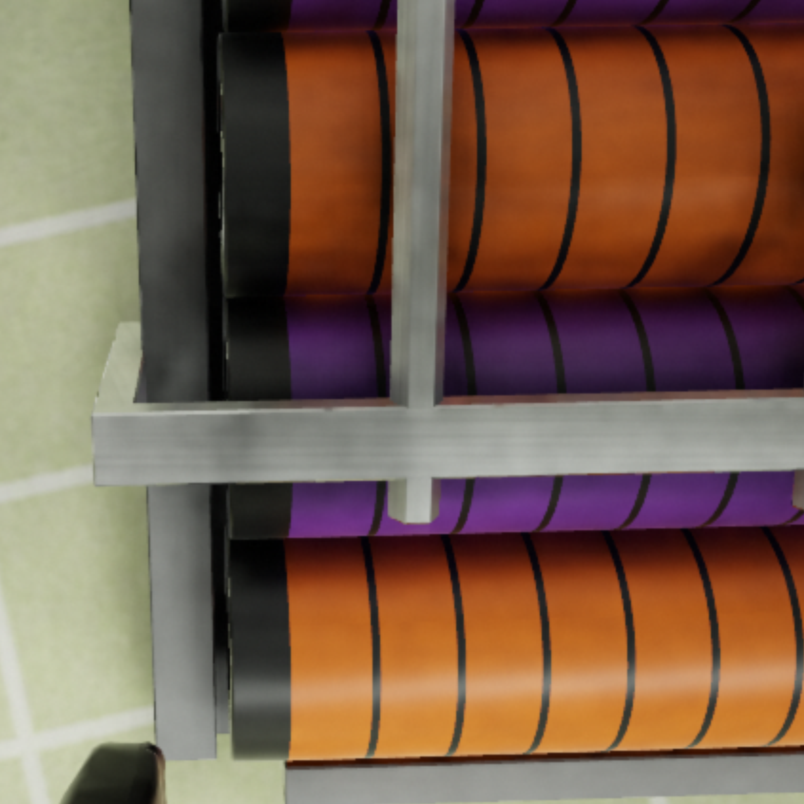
(1) Teleop question: on the wrist feed, do I drive up or down to aim at the spot at (248, 234)?
Solution: To point right at the spot at (248, 234), the image-frame shift for the gripper is up.
(2) How far into the scene is the spot at (154, 479), counting from the camera?
Solution: In camera coordinates, the spot at (154, 479) has a depth of 12.7 cm.
(3) How far do I need to slide sideways to line up with the spot at (248, 234)?
Solution: For the fingers to line up with the spot at (248, 234), the hand should shift 4.1 cm to the left.
(4) Exercise: find the lateral displacement from the fingertips to the spot at (154, 479).
Solution: Centering the tool tip on the spot at (154, 479) calls for a sideways translation of 5.1 cm to the left.
